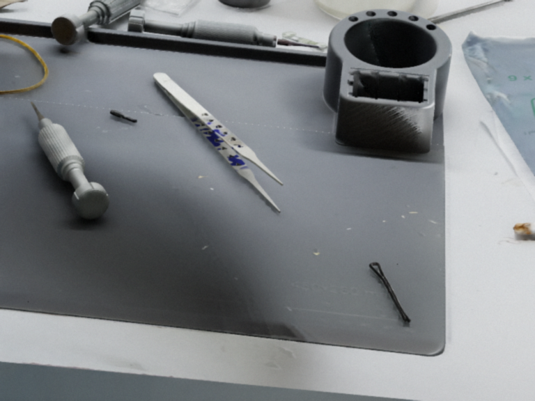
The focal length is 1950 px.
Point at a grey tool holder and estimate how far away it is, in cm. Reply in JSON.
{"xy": [393, 51], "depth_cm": 111.4}
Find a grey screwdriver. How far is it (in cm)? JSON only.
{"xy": [204, 27], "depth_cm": 113.5}
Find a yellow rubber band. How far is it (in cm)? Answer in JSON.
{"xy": [36, 86], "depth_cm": 107.7}
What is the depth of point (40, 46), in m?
1.125
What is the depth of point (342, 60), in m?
1.066
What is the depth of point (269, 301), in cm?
91.4
